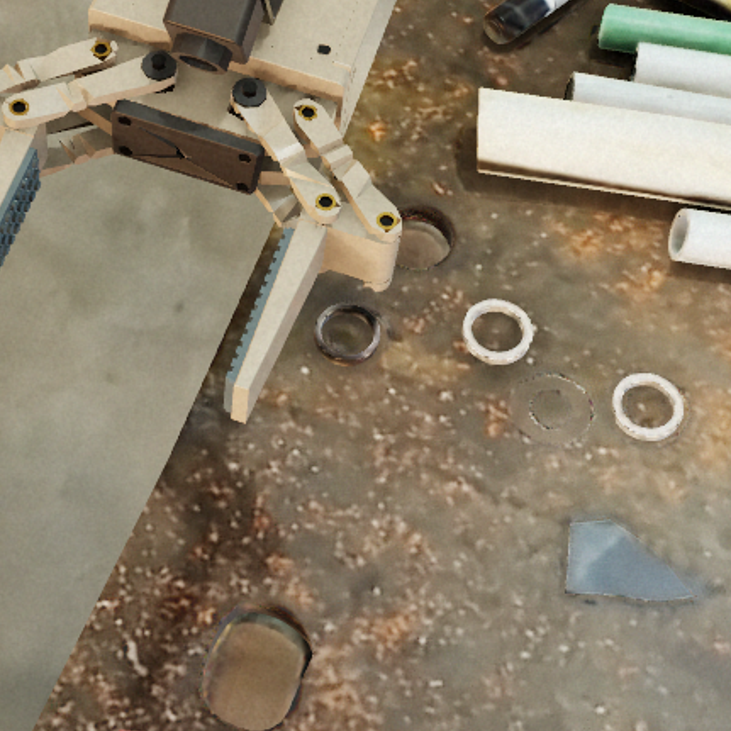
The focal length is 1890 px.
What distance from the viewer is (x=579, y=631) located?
68.0cm

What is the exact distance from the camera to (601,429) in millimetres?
720

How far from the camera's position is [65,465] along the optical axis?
5.067ft

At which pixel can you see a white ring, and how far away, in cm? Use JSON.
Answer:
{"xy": [521, 321], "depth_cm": 73.5}

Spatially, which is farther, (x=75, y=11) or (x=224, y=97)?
(x=75, y=11)

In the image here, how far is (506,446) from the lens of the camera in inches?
28.06

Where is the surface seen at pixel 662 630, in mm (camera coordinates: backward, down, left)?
(-684, 95, -107)

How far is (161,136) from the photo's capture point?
56.3 cm

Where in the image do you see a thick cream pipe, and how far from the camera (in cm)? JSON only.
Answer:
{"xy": [589, 151], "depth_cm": 74.5}

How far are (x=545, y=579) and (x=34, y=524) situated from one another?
0.894m

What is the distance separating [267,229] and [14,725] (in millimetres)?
491

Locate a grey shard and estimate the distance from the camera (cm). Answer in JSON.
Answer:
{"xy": [647, 575], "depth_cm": 69.2}

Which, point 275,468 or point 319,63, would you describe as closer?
point 319,63

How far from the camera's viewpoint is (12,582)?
4.898ft

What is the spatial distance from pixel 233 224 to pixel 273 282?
1.141 meters

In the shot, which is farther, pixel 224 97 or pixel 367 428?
pixel 367 428

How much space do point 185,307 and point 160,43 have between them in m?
1.062

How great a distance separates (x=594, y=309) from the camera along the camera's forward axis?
746mm

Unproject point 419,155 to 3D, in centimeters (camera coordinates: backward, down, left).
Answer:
(-77.2, -8.6, -2.2)

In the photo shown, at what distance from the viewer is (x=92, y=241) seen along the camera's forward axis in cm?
164.5
